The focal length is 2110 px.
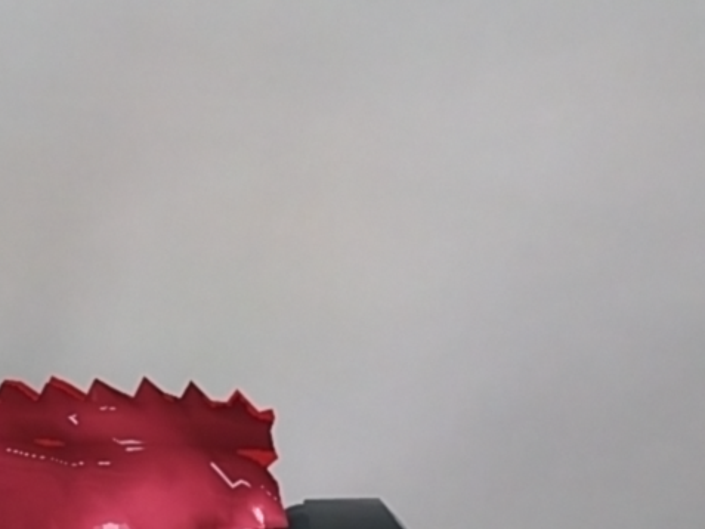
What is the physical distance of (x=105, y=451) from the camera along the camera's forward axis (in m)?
0.100

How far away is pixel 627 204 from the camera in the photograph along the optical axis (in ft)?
0.706

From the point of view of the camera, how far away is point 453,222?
21.4 cm

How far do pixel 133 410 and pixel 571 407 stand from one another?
0.129 metres

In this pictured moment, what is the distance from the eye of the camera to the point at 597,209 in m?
0.215

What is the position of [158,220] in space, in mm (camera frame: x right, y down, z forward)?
(-19, -4, 210)

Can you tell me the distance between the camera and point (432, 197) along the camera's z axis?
8.36 inches

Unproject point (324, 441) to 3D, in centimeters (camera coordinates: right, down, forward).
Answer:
(-0.3, 1.9, 22.2)

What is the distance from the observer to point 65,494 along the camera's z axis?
0.101 m

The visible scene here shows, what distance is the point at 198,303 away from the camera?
8.43 inches

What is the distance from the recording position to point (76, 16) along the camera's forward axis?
201 mm

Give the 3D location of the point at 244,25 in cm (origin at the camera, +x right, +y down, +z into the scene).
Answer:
(-1.0, -2.3, 20.3)

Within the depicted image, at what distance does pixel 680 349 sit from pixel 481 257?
0.024 m

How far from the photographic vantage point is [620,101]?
21.1cm

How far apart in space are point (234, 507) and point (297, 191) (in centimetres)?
11.2
